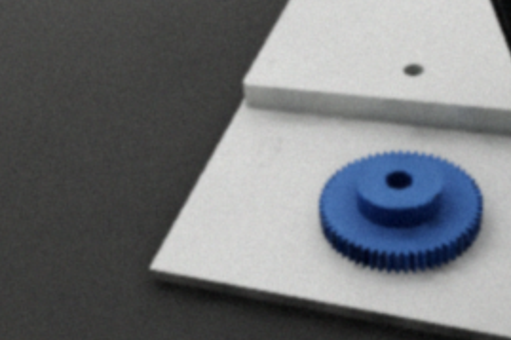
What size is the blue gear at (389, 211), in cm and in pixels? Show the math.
True size ≈ 6.2 cm
Opposite edges: (319, 211), (482, 211)
Size in pixels = 482 − 319 = 163 px
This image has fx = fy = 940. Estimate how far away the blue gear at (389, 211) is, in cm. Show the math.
Depth = focal length × true size ÷ size in pixels = 940 × 6.2 ÷ 163 = 35.8 cm
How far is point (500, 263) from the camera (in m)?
0.35
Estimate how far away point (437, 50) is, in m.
0.43
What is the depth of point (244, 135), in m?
0.44
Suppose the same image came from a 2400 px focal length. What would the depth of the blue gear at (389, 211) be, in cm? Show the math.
Depth = focal length × true size ÷ size in pixels = 2400 × 6.2 ÷ 163 = 91.3 cm
